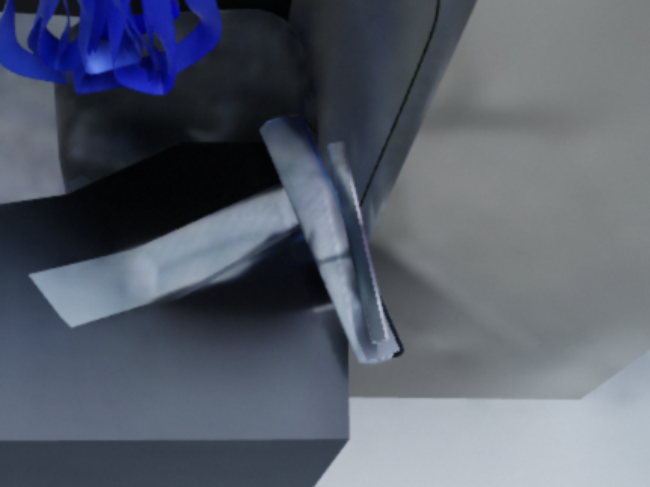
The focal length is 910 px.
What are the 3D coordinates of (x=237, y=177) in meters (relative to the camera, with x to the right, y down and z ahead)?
(-0.077, -0.057, 0.800)

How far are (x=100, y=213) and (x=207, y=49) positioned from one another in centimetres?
31.5

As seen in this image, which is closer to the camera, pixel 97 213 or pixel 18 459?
pixel 18 459

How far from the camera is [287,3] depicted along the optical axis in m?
1.280

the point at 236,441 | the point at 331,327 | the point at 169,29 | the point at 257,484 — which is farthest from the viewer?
the point at 257,484

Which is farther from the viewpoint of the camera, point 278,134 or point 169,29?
point 278,134

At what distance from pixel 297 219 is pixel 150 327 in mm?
147

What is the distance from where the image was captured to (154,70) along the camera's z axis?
502 millimetres

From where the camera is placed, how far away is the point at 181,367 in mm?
713

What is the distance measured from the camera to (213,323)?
2.406ft

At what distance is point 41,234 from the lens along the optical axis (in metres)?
0.749

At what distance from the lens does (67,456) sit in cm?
71.6

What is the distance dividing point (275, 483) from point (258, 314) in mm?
193

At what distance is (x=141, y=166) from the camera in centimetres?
79.1

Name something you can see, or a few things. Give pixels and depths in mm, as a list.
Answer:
- dark grey case (107, 409): 689 mm

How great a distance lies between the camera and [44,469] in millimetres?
754

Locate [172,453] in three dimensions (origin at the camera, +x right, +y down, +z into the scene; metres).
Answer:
(-0.124, 0.169, 0.721)

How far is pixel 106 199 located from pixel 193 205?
0.242 ft
